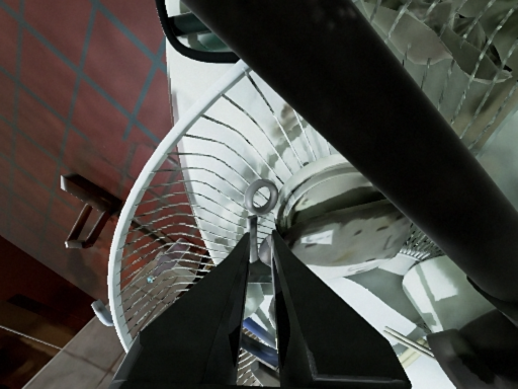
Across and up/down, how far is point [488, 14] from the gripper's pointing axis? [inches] 4.7 inches to the right, 4.8 inches up.
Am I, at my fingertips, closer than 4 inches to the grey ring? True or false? True.
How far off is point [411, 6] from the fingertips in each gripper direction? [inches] 2.4 inches to the right, 4.6 inches up, 0.5 inches forward.
